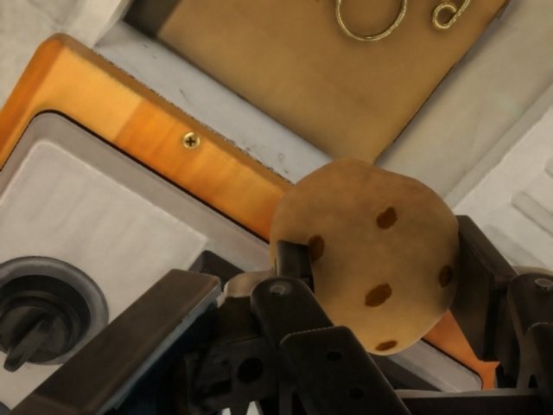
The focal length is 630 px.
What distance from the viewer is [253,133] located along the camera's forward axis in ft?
0.915

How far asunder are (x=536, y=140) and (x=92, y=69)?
0.167m

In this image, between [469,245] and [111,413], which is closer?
[111,413]

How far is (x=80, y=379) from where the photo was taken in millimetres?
90

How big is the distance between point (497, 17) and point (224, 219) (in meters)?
0.191

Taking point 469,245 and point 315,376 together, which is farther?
point 469,245

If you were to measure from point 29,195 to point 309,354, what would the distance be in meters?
0.161

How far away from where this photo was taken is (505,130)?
0.872 ft

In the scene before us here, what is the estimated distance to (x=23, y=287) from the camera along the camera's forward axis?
231 mm

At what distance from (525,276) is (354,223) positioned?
0.038 meters

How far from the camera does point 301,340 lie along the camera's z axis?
9.9cm

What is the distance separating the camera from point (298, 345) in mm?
97

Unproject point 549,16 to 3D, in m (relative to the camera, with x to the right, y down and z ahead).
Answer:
(0.125, -0.087, 0.286)

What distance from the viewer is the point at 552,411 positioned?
0.287 feet

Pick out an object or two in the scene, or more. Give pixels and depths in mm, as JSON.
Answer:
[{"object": "stove knob", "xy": [59, 323], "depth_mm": 231}, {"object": "metal hook", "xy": [403, 2], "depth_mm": 304}]

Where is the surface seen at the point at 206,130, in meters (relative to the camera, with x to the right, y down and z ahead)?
(-0.027, -0.030, 0.242)

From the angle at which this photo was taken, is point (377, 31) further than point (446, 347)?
Yes

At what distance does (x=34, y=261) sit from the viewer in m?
0.234
